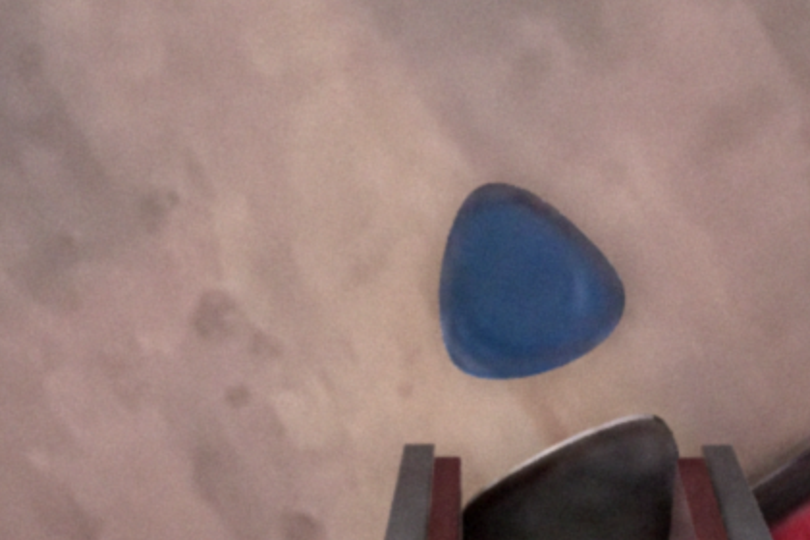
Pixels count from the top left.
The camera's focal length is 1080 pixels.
What's the blue pry pick located at <540, 319>'s width?
1: 1.7cm
2: 2.9cm
3: 1.0cm
Answer:
2
Which one is less deep in the scene, the blue pry pick located at <540, 319> or the black guitar pick located at <606, 508>?
1: the black guitar pick
2: the blue pry pick
Answer:
1
Give an estimate of the distance between the blue pry pick located at <540, 319> and the black guitar pick located at <606, 508>.
1: 5.2cm
2: 12.2cm
3: 3.4cm
4: 7.9cm
Answer:
1
